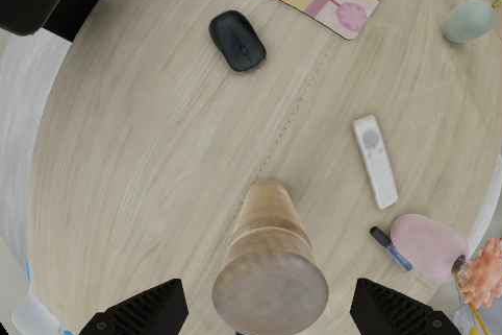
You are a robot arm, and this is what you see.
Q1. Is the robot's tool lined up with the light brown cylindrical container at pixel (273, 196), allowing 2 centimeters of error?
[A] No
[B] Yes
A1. A

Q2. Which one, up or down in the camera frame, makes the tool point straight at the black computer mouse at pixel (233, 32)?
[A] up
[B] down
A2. A

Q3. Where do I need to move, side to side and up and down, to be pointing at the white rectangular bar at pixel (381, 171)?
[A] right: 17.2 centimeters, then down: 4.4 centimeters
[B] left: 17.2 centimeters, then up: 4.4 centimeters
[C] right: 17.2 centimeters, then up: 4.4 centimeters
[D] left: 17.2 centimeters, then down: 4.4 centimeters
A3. C

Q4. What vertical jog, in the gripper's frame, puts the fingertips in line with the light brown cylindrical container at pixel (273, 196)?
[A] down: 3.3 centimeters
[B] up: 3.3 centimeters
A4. B

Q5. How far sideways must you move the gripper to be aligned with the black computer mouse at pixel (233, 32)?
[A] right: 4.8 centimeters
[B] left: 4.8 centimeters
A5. B

